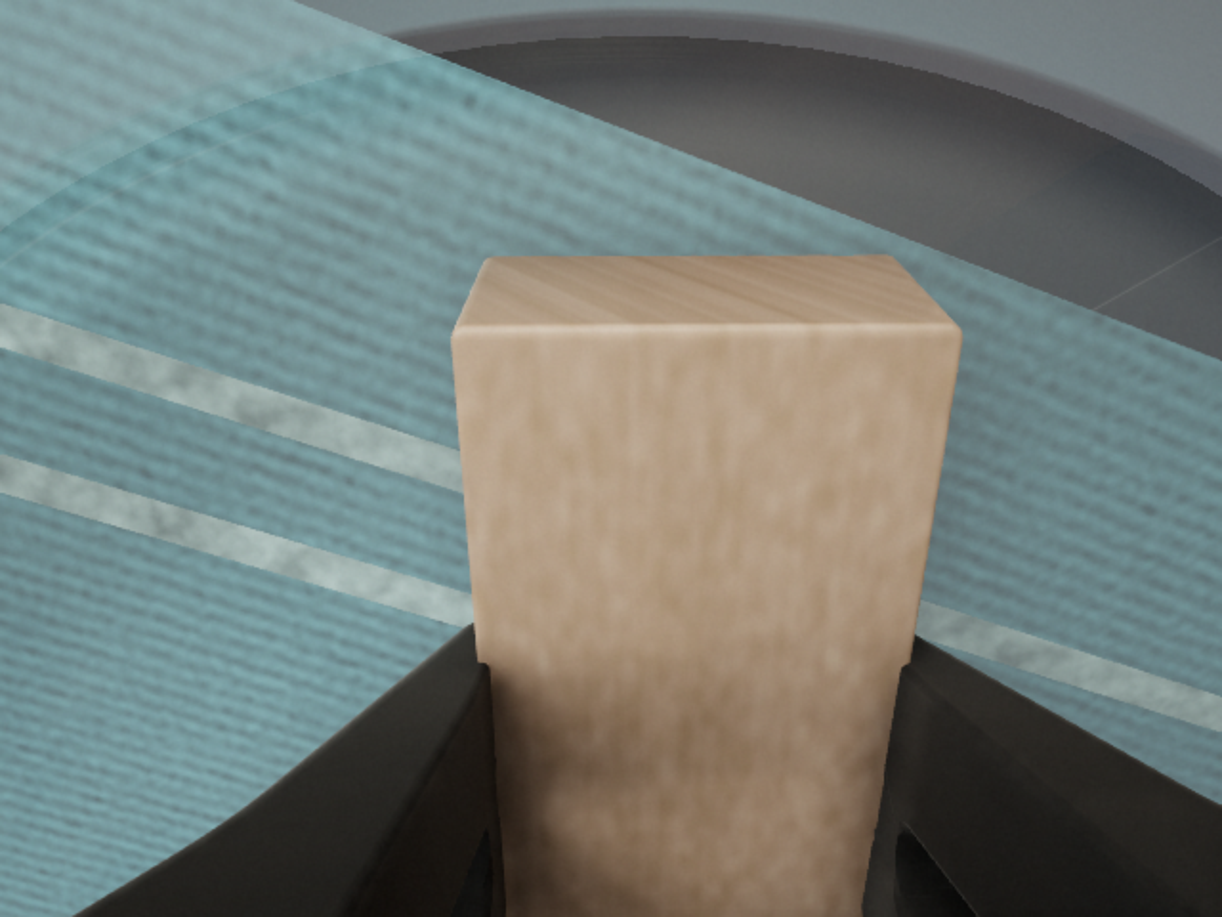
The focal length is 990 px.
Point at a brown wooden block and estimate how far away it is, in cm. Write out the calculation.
Position in the image: (728, 642)
Edge pixels: (472, 585), (922, 585)
Size in the image = 922 − 472 = 450 px
Physical size ≈ 2.7 cm
Distance = focal length × physical size ÷ size in the image = 990 × 2.7 ÷ 450 = 5.9 cm
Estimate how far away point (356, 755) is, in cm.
4.7
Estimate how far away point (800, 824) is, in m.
0.068
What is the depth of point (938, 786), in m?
0.055
